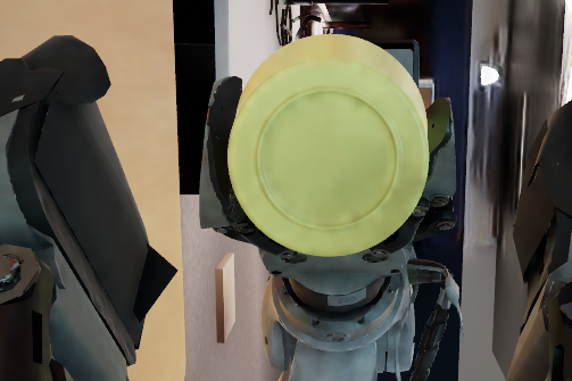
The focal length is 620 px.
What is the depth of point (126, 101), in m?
0.732
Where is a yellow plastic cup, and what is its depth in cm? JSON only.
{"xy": [355, 139], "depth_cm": 16.3}
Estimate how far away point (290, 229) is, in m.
0.165
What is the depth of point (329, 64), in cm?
15.9
